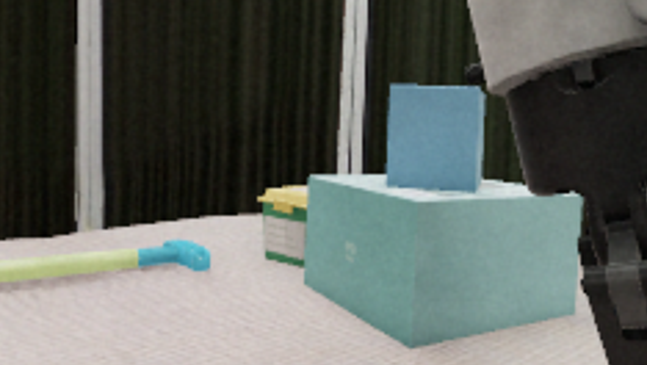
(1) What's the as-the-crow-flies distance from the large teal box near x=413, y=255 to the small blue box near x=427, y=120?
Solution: 11.1 cm
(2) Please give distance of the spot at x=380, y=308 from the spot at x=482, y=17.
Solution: 23.6 cm
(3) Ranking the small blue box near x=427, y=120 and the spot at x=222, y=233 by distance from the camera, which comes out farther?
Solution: The spot at x=222, y=233
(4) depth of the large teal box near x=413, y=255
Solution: 37.0 cm
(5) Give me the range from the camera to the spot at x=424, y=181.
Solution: 43.0 cm
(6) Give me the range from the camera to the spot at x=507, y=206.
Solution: 40.1 cm
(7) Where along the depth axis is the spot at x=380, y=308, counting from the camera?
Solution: 40.5 cm
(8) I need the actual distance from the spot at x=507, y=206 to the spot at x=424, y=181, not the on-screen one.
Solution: 6.5 cm
